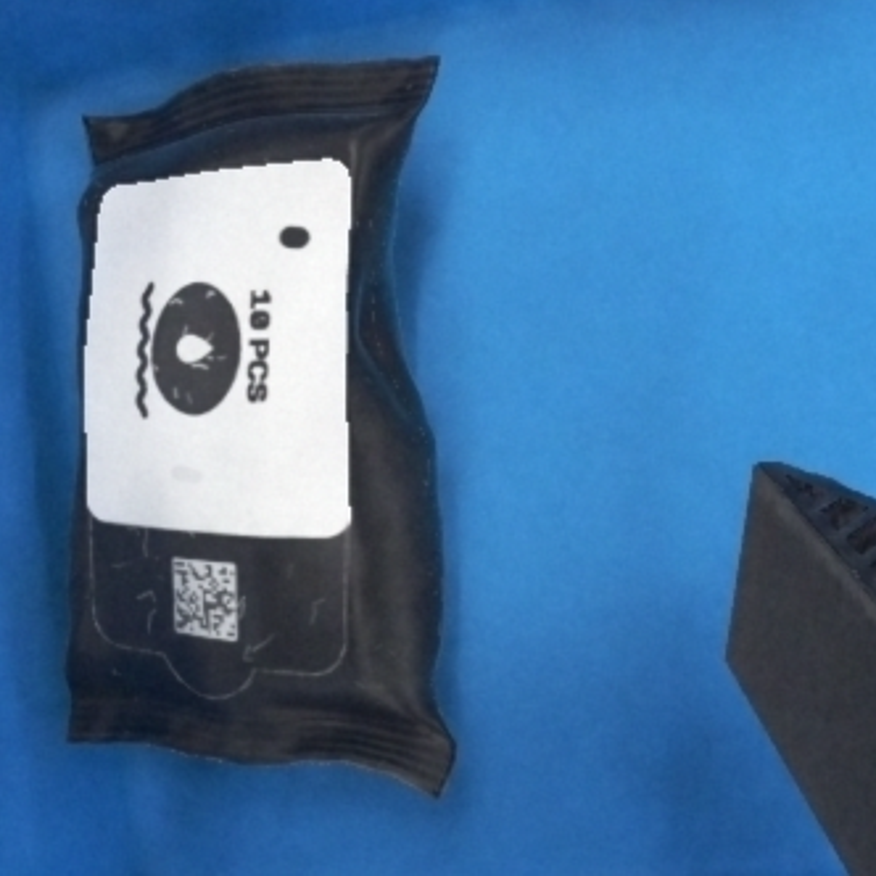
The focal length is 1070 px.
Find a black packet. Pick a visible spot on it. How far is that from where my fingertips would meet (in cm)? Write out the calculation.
Where the fingertips would meet: pixel (349, 493), depth ≈ 13.7 cm
Black packet: pixel (317, 460), depth ≈ 18.2 cm
Forward = object depth - fingertip depth = 18.2 - 13.7 = 4.5 cm
Right of the fingertips ≈ -0.5 cm
Down from the fingertips ≈ 0.0 cm
Total distance = √(forward² + right² + down²) = √(4.5² + (-0.5)² + 0.0²) = 4.5 cm
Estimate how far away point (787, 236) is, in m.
0.222
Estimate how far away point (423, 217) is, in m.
0.227
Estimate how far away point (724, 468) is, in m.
0.221
